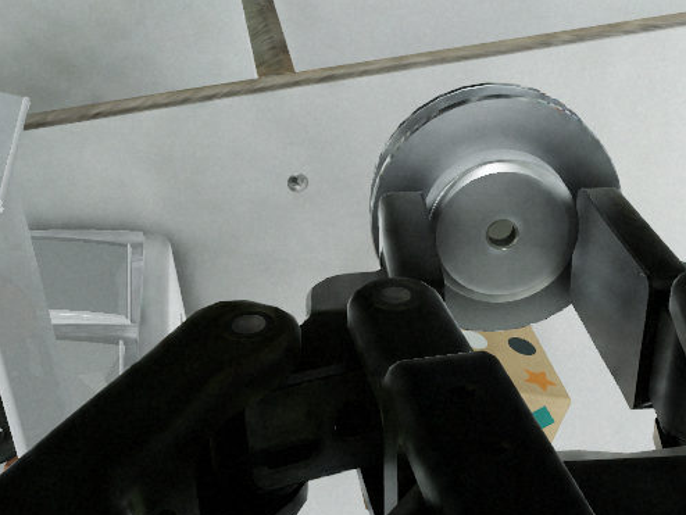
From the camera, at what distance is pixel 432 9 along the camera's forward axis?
613mm

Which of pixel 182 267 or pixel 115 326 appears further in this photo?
pixel 182 267

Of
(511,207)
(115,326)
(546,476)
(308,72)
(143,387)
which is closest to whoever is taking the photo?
(546,476)

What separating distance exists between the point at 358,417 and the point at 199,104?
205 mm

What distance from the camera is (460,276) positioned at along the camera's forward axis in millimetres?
161

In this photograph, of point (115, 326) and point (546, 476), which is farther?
point (115, 326)

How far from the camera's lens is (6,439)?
211 millimetres

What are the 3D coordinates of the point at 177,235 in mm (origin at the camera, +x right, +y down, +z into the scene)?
(-57, -8, 328)

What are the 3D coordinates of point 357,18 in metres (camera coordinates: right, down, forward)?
(0.009, -0.154, 0.609)

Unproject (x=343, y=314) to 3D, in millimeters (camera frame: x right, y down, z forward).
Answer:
(0, 8, 127)

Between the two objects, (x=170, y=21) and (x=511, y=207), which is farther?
(x=170, y=21)

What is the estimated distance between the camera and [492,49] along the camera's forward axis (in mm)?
316

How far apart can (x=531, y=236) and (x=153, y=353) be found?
7.4cm

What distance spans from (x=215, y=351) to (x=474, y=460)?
0.04 meters

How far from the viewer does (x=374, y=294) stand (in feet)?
0.39

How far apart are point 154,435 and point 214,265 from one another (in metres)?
0.24

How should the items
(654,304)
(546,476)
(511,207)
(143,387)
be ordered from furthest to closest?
(511,207) > (654,304) > (143,387) > (546,476)

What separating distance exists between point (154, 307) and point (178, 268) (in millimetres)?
48

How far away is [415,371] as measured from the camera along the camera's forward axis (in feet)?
0.31

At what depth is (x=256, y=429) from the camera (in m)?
0.11

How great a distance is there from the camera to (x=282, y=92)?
0.31 meters

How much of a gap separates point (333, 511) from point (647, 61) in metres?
0.23

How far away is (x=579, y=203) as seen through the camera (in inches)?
6.31
